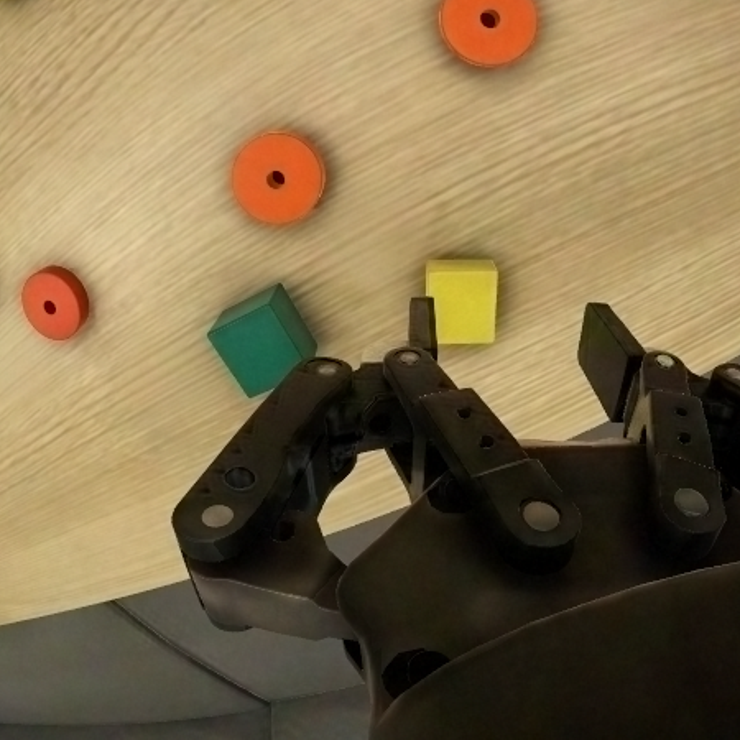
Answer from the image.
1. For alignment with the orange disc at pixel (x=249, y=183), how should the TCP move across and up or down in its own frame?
Left: 93 mm, then up: 38 mm
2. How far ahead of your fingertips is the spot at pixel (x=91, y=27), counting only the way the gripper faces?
57 mm
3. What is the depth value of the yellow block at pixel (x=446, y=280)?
210 mm
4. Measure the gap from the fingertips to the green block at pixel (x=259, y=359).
103 mm
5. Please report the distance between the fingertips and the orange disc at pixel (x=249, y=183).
111 mm
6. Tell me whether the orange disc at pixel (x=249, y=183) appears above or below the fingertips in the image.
Above
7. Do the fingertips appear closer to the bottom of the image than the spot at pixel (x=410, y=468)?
No
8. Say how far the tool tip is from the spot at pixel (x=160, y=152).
155 mm
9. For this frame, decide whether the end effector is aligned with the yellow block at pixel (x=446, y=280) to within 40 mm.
Yes
